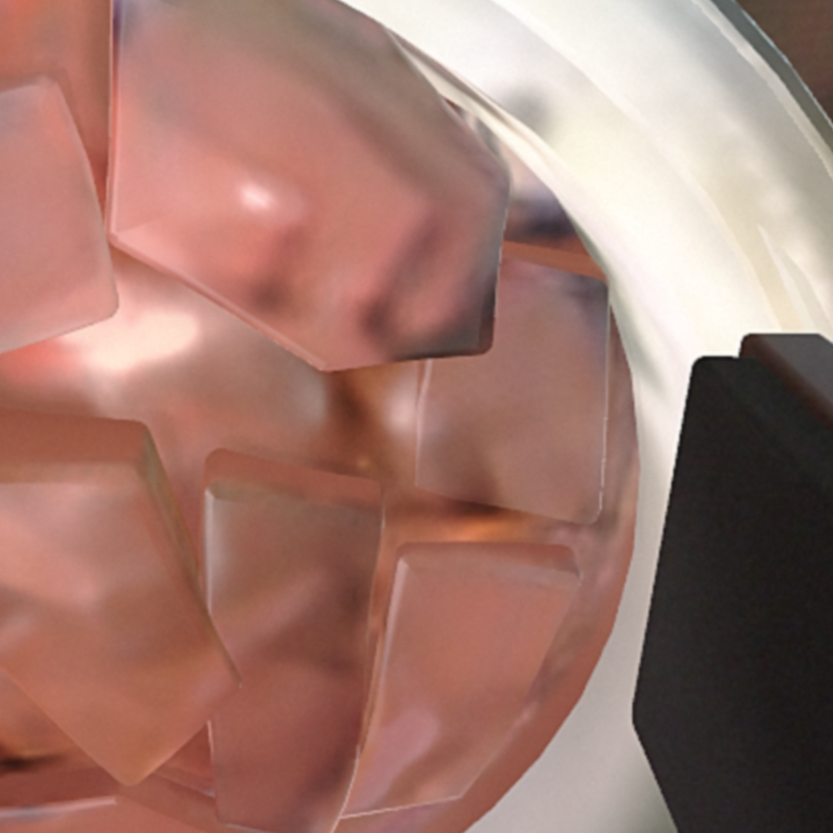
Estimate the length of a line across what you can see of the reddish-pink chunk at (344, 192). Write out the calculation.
Real size ~ 4.0 cm
Edge pixels: (110, 52), (497, 284)
Size in the image = sqrt((497 - 110)**2 + (284 - 52)**2) = 451 px
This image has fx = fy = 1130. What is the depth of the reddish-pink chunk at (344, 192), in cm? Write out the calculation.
Distance = focal length * real size / size in the image = 1130 * 4.0 / 451 = 10.0 cm
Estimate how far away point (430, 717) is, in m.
0.138
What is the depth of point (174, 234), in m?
0.103
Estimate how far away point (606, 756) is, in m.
0.139
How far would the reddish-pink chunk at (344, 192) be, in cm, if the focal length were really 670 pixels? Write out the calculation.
Distance = focal length * real size / size in the image = 670 * 4.0 / 451 = 5.9 cm
